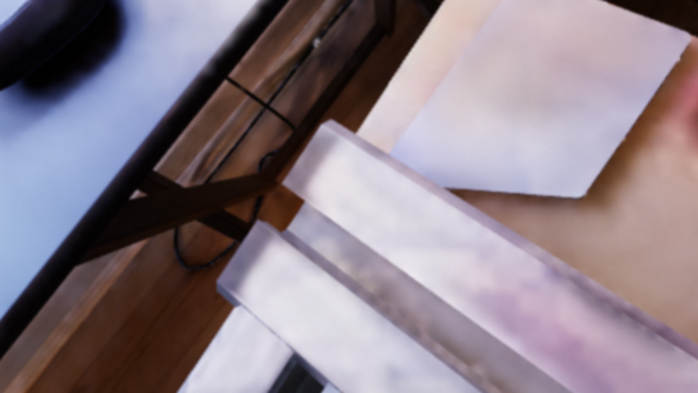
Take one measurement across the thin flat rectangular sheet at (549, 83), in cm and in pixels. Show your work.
Real size: about 5.8 cm
Edge pixels: (475, 191), (607, 2)
Size in pixels = sqrt((607 - 475)^2 + (191 - 2)^2) = 231 px
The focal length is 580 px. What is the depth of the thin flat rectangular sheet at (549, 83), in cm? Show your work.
Depth = focal length * real size / size in pixels = 580 * 5.8 / 231 = 14.6 cm
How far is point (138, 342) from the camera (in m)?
0.981
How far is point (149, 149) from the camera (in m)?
0.264
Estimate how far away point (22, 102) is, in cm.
29.2
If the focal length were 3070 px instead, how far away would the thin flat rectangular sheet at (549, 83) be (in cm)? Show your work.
Depth = focal length * real size / size in pixels = 3070 * 5.8 / 231 = 77.1 cm
